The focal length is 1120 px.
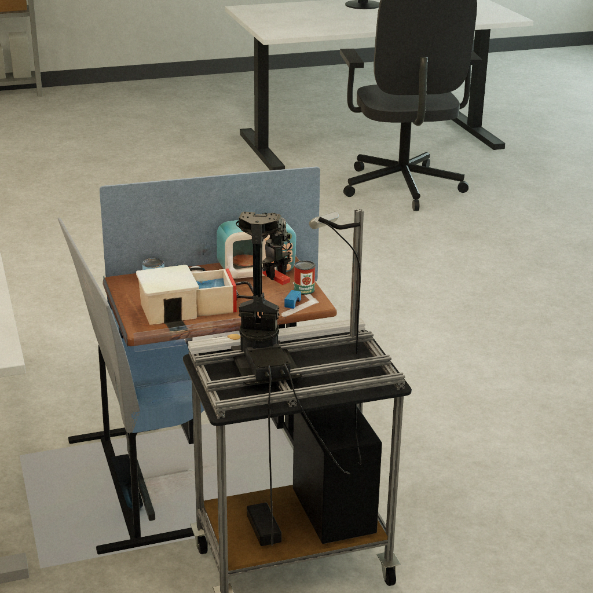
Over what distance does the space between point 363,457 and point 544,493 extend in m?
0.861

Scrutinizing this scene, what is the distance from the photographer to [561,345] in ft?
14.268

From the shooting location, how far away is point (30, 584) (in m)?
3.115

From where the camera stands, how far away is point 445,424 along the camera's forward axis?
12.638ft

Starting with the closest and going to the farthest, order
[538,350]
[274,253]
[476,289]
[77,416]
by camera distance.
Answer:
[274,253], [77,416], [538,350], [476,289]

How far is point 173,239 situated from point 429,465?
3.638 ft

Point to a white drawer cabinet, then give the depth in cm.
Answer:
[174,285], 307.5 cm

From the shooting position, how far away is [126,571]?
316.9 centimetres

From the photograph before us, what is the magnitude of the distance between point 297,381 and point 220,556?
50.2cm

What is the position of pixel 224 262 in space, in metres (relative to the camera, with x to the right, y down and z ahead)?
(-0.210, -0.101, 3.303)

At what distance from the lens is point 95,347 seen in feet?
14.080

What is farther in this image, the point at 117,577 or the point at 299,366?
the point at 117,577

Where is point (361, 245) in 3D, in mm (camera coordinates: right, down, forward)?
(166, -132, 2891)

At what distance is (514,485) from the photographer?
3547mm

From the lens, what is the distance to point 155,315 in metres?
3.074

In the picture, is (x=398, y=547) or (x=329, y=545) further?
(x=398, y=547)

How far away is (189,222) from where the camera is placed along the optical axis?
11.012 ft

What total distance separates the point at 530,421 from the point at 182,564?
4.468ft
